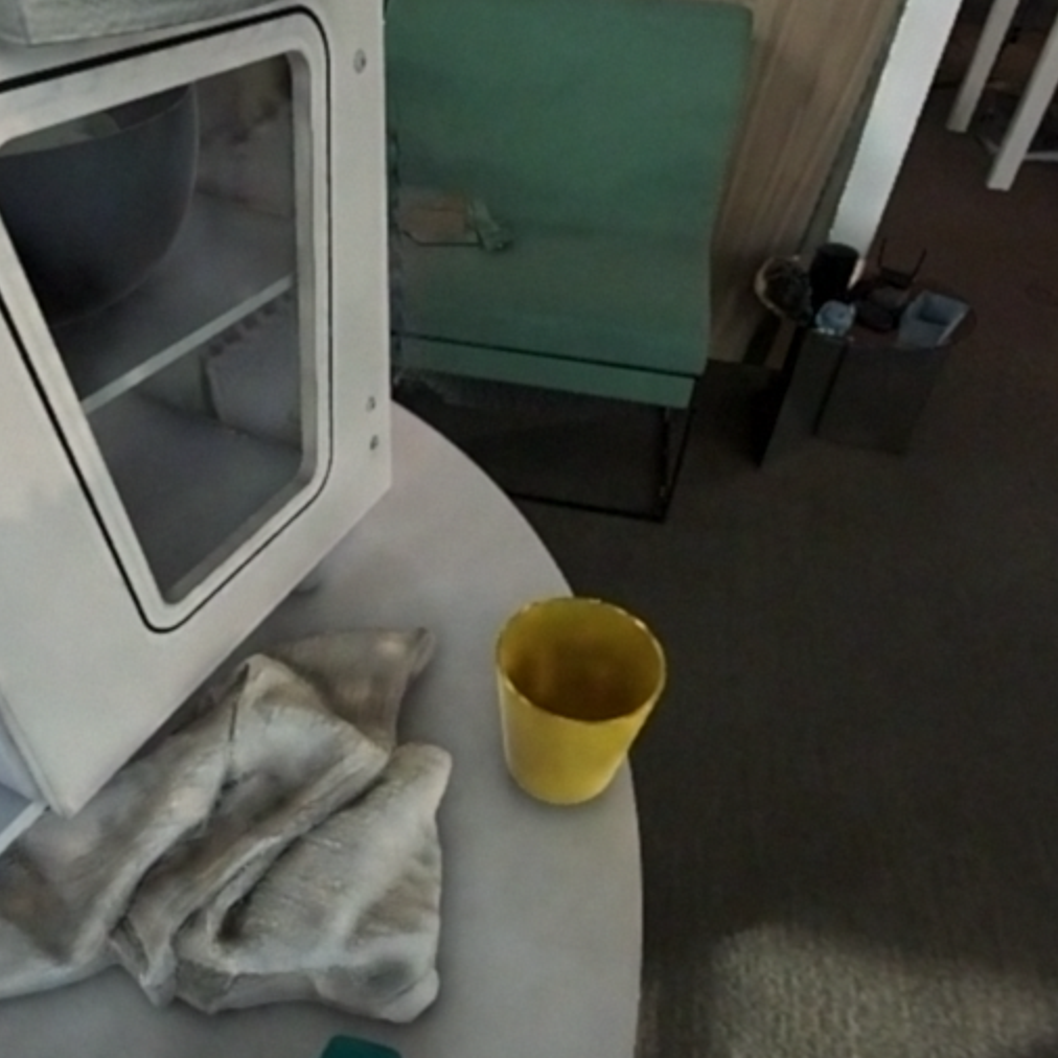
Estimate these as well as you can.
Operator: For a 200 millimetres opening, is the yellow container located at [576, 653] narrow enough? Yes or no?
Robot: Yes.
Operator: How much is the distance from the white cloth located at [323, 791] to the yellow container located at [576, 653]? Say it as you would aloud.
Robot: One hundred forty-five millimetres.
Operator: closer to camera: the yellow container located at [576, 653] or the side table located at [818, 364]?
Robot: The yellow container.
